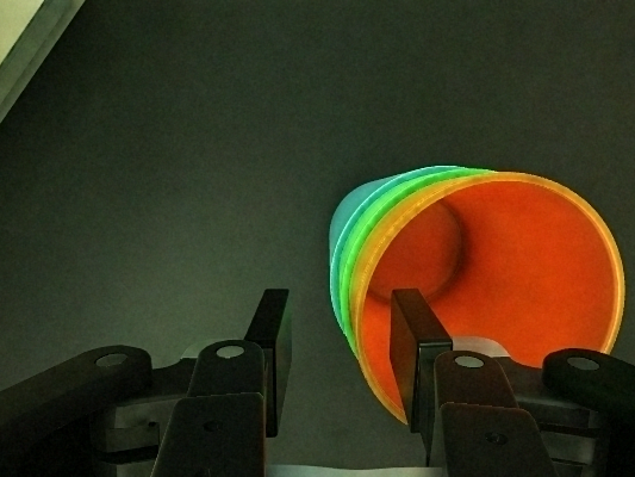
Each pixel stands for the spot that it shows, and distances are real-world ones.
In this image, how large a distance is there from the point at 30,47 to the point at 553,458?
0.242m

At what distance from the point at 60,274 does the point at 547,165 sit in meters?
0.256

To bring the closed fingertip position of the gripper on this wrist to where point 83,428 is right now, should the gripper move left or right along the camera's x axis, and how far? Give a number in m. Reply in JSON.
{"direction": "left", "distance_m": 0.047}

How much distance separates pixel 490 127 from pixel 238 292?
0.513 feet

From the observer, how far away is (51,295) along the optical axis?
0.785 ft

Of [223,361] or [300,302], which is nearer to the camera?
[223,361]

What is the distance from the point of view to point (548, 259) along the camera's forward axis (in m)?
0.161

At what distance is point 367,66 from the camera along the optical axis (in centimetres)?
23.5

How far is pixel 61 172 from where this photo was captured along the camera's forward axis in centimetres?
22.8

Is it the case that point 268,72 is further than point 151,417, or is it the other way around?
point 268,72

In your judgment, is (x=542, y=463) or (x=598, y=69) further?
(x=598, y=69)

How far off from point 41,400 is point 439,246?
17.0 cm

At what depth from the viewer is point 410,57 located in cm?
23.7

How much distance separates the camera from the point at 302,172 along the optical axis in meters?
0.242

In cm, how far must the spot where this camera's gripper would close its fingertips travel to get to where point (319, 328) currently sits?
12.9

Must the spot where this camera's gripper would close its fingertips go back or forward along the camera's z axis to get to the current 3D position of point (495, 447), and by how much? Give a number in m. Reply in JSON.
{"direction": "back", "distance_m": 0.079}

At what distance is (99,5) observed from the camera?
0.709 ft

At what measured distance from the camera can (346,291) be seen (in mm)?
147

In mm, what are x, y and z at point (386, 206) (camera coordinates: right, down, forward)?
(21, -9, 143)

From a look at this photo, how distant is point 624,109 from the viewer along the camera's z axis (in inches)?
10.09

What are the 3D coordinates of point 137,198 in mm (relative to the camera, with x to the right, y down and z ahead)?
(-87, -19, 235)

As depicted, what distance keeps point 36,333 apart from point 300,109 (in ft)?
0.561

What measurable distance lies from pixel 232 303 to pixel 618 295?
0.175m

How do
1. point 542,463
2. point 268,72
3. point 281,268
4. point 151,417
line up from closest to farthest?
point 542,463
point 151,417
point 268,72
point 281,268

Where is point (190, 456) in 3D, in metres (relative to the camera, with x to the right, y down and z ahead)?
(-0.014, 0.023, 0.052)

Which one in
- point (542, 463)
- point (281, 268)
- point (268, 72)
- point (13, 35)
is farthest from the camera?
point (281, 268)

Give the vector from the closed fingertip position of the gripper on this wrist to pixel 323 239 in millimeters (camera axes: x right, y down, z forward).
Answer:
(-3, -23, 117)
